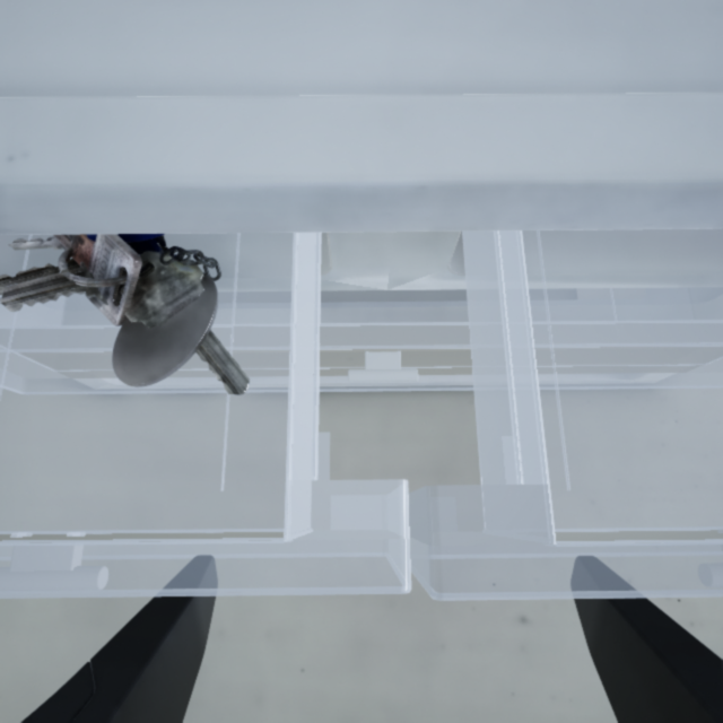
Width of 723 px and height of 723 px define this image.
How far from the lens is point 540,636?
0.286 meters

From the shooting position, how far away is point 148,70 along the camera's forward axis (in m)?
0.104

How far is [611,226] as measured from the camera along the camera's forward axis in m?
0.110

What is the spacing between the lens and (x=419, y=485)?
0.309 metres

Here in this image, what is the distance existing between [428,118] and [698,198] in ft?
0.178

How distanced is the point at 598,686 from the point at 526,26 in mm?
311

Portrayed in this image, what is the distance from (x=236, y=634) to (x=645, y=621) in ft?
0.795

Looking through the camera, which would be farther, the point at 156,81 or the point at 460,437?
the point at 460,437

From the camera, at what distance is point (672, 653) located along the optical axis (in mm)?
94

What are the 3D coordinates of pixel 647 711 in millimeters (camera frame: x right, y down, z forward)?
(54, 66, 98)

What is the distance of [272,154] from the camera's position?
3.76 inches

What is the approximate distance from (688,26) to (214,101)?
0.098m

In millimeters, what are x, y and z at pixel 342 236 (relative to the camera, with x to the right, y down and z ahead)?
(-5, -36, 150)

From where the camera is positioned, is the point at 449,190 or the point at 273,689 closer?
the point at 449,190

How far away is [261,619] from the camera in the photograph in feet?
0.944

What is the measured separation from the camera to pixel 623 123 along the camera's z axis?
97 mm

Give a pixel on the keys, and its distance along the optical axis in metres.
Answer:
(149, 305), 0.159 metres
